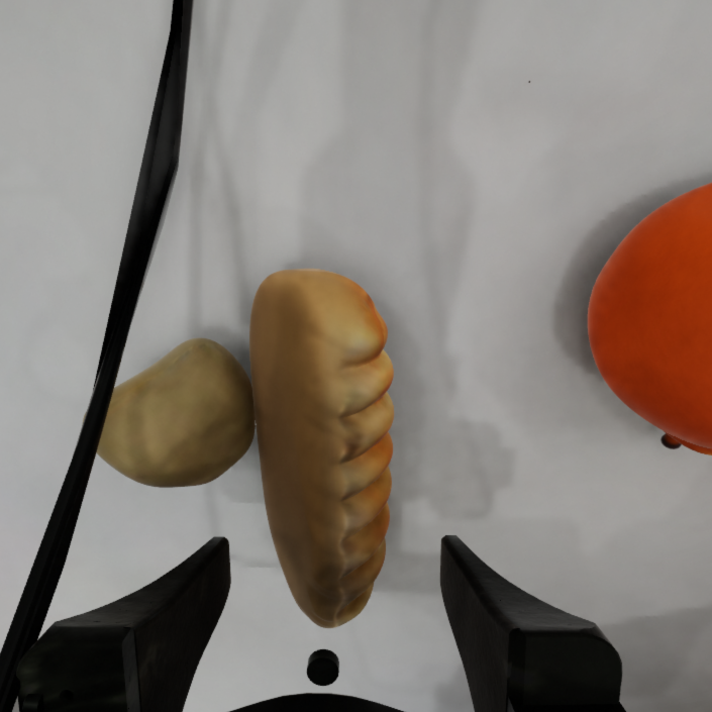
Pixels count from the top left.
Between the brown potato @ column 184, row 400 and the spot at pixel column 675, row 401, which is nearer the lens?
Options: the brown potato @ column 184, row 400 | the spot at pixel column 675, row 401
the spot at pixel column 675, row 401

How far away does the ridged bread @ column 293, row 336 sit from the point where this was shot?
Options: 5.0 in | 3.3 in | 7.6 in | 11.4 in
5.0 in

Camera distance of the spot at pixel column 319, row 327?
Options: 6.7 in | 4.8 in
4.8 in

